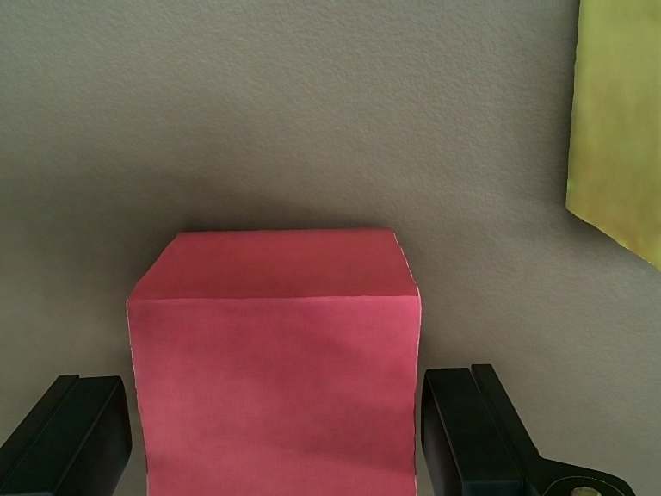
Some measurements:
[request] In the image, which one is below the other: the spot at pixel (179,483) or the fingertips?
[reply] the spot at pixel (179,483)
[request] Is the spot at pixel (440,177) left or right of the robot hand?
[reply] right
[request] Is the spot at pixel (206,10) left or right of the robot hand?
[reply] left
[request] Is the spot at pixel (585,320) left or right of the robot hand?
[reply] right
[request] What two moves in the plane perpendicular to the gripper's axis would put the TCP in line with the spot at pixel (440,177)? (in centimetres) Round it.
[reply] 4 right, 5 up
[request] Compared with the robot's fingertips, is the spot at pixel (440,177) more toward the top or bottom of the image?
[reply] top
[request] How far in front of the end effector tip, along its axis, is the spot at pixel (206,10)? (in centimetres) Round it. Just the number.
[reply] 3
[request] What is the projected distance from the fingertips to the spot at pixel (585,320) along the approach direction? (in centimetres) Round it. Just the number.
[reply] 3
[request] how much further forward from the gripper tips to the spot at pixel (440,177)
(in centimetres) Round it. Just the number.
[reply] 3
